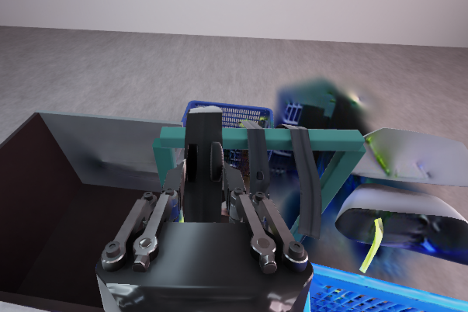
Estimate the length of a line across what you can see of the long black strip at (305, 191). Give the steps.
Actual span ≈ 19.0 cm
Opposite edges: (290, 124), (316, 238)
Apparent span = √((316 - 290)² + (238 - 124)²) = 117 px
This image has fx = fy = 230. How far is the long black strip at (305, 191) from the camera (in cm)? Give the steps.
Depth = focal length · actual span / apparent span = 230 · 19.0 / 117 = 37.4 cm
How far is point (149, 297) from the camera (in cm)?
8.4
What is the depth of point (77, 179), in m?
1.206
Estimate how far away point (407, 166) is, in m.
1.095
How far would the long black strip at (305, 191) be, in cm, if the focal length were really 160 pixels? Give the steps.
Depth = focal length · actual span / apparent span = 160 · 19.0 / 117 = 26.0 cm
